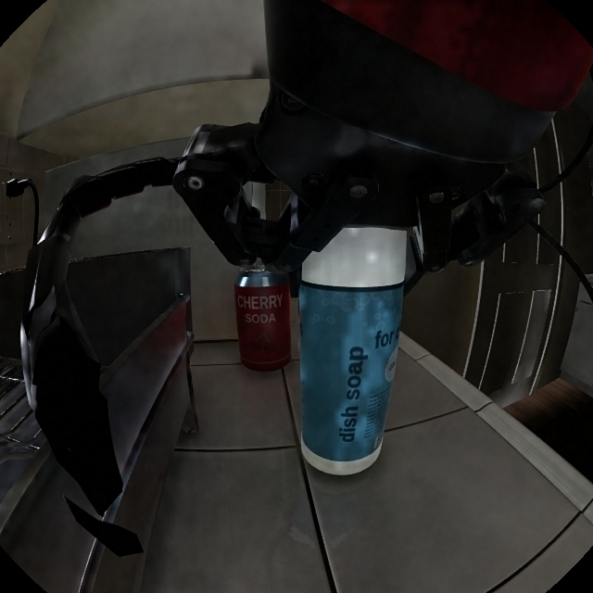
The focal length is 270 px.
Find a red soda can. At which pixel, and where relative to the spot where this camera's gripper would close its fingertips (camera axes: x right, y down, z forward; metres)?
(256, 286), offset (-0.074, -0.003, 0.110)

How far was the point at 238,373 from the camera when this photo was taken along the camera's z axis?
309 mm

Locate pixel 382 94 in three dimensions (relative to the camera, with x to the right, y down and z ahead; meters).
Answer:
(0.013, -0.031, 0.031)

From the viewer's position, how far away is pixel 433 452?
16.8 cm

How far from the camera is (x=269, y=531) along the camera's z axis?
11.5 centimetres

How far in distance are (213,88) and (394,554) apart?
455mm

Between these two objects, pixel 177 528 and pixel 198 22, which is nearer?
pixel 177 528

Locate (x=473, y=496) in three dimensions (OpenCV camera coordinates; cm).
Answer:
(12.1, 13.6, 11.7)

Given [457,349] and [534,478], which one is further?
[457,349]

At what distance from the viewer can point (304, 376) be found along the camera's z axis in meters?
0.153

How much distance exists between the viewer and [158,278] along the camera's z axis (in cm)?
19.2

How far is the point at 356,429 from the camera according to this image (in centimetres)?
14.1

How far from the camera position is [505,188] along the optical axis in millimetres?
74

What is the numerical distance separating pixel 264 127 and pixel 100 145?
0.488 metres

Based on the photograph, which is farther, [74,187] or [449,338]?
[449,338]

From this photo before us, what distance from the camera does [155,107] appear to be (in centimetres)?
26.4

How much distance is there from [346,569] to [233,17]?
0.536m

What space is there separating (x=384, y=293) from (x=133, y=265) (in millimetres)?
186
